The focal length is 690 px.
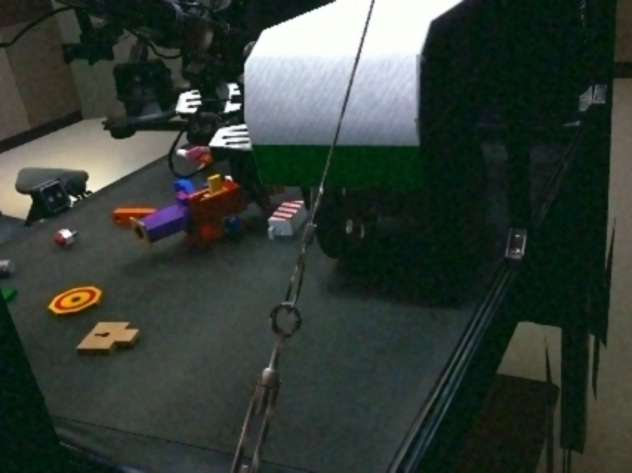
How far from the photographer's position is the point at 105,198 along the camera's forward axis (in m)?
1.154

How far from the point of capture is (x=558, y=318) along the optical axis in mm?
1480

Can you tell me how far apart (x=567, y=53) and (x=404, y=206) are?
2.117ft

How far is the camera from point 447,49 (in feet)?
2.024

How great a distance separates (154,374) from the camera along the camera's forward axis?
2.186 feet

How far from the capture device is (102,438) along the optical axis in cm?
59.3

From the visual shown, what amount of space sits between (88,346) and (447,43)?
46.6cm

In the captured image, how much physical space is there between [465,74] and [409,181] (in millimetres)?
164

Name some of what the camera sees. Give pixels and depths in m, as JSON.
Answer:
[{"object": "housing", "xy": [159, 225], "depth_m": 0.879}, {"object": "striped block", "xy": [287, 213], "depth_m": 0.918}, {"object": "yellow octagonal disc", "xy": [91, 294], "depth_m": 0.826}, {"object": "beige plate", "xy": [117, 334], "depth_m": 0.725}]

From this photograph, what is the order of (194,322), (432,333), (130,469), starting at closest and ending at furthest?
(130,469) → (432,333) → (194,322)

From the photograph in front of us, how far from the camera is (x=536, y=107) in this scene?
1275 mm

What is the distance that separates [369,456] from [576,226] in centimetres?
89.3

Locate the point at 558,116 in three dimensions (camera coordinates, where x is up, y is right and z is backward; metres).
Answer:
(0.218, 0.438, -1.225)

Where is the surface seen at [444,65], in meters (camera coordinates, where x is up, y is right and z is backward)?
(0.153, 0.115, -0.611)

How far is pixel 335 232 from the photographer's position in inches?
29.67

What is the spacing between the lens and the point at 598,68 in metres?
1.199

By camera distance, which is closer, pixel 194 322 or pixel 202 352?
pixel 202 352
